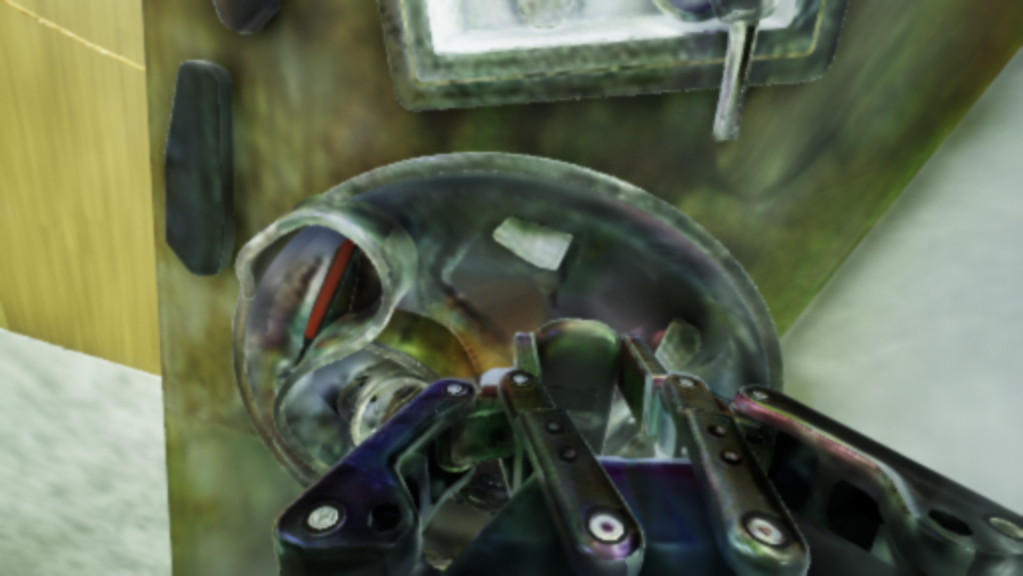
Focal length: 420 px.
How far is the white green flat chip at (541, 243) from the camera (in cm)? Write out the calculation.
Real size: about 3.3 cm
Edge pixels: (501, 224), (563, 254)
Apparent size = sqrt((563 - 501)^2 + (254 - 224)^2) = 69 px
Depth = focal length * real size / apparent size = 420 * 3.3 / 69 = 20.1 cm
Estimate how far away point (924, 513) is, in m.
0.076
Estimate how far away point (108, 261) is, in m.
1.094
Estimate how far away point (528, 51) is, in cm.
15.6
